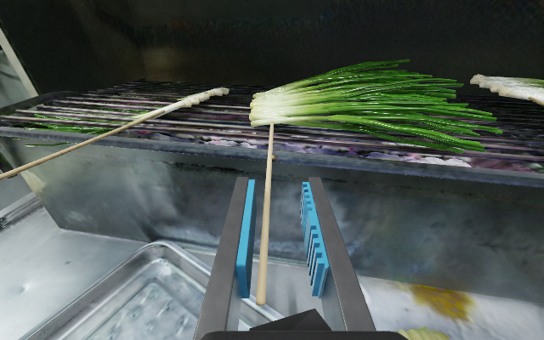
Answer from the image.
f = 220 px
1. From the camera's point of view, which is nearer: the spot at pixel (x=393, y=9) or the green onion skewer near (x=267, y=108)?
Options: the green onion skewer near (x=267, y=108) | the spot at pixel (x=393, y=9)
the green onion skewer near (x=267, y=108)
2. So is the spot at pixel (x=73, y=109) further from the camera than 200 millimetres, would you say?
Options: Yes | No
Yes
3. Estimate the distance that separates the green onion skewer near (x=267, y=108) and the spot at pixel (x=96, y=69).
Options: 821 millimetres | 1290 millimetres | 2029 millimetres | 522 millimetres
522 millimetres
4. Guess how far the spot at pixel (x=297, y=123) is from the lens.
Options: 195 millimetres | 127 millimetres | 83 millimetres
195 millimetres
